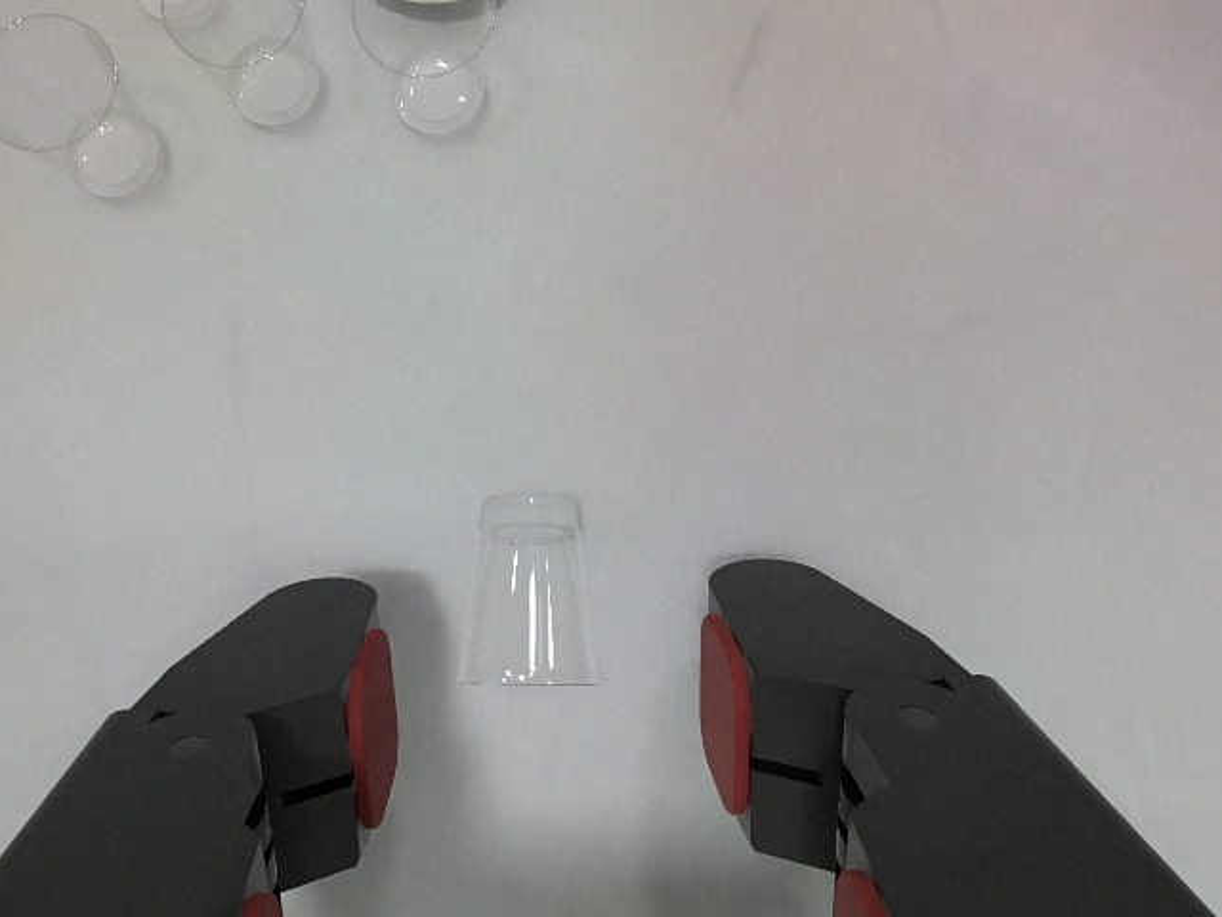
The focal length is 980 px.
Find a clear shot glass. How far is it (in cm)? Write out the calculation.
Pixel: (531, 621)
Opposite edges: (527, 492), (527, 685)
Size in the image = 685 − 492 = 193 px
True size ≈ 4.4 cm
Depth = focal length × true size ÷ size in the image = 980 × 4.4 ÷ 193 = 22.3 cm
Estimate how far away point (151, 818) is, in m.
0.14
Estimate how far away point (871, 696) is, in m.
0.16
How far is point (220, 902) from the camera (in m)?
0.12
